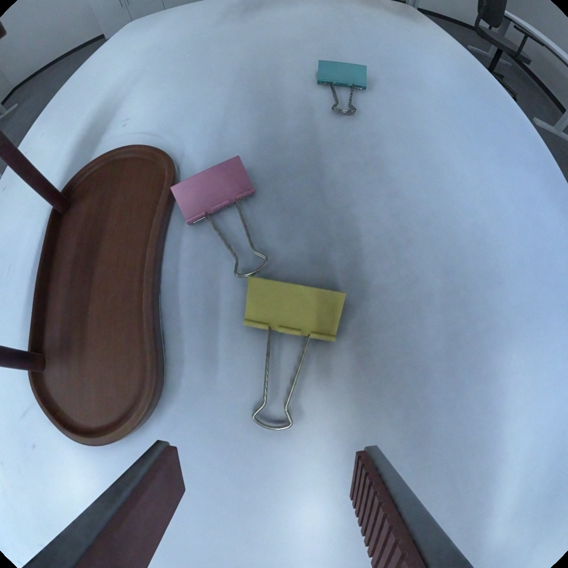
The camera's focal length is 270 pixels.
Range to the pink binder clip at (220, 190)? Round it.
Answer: 17 centimeters.
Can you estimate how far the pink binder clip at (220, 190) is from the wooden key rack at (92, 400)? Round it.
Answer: 16 centimeters.
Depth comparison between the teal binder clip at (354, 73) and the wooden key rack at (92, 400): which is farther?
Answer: The teal binder clip.
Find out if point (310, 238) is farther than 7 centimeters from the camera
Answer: Yes.
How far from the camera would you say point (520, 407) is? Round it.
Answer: 12 centimeters.
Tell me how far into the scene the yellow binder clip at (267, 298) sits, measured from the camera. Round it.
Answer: 14 centimeters.
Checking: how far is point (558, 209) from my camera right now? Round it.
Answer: 17 centimeters.
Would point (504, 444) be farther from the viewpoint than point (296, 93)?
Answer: No.
